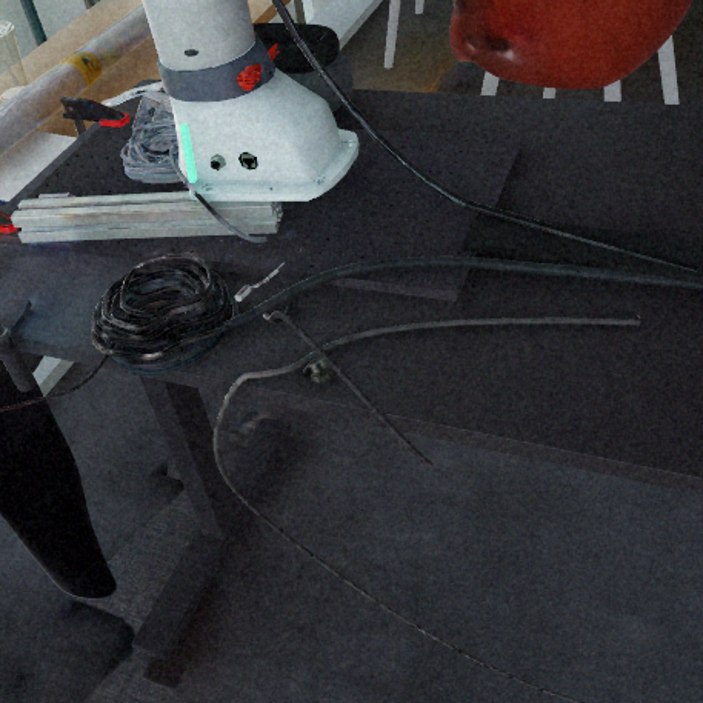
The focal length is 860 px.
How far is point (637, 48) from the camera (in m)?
1.936
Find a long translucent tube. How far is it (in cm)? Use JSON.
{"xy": [80, 66], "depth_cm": 158.3}
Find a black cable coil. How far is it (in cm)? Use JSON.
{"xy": [179, 280], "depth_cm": 97.4}
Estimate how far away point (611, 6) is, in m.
1.838
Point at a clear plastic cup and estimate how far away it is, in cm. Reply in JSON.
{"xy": [3, 71], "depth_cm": 162.4}
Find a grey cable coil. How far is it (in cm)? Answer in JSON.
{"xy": [139, 153], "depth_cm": 114.6}
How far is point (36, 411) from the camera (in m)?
1.336
